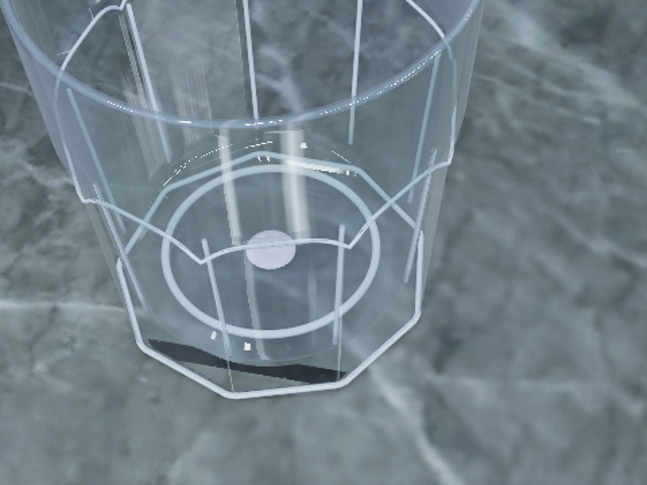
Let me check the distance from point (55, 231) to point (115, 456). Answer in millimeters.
The distance is about 58 millimeters.
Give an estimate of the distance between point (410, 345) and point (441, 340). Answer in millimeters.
About 6 millimeters apart.
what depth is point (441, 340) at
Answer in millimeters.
I'd estimate 371 millimeters.
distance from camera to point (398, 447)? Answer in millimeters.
Roughly 355 millimeters from the viewpoint.
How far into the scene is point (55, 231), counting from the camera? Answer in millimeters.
It's about 391 millimeters away.
